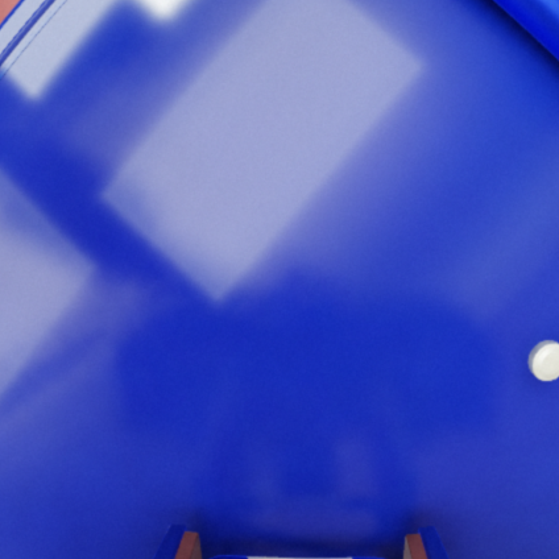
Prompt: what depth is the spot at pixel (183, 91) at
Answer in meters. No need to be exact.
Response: About 0.10m.

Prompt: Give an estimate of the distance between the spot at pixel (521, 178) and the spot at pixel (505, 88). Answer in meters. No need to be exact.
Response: 0.02m

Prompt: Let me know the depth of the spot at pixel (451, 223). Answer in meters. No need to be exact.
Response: About 0.11m.

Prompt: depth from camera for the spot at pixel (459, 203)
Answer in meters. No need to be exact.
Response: Somewhere near 0.11m.

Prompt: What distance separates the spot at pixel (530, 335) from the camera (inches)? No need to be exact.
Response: Its depth is about 4in.

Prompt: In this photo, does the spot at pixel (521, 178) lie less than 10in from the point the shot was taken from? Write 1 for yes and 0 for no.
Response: 1

